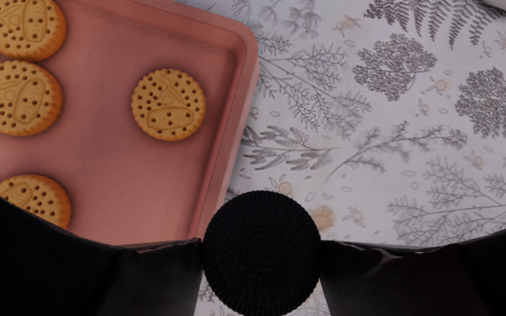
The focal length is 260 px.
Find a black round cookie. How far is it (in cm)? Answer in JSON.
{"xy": [239, 260], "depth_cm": 9.8}
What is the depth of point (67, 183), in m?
0.18
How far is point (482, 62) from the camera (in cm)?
23.5
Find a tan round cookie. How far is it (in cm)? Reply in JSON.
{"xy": [160, 102], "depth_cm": 17.7}
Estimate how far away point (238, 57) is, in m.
0.19
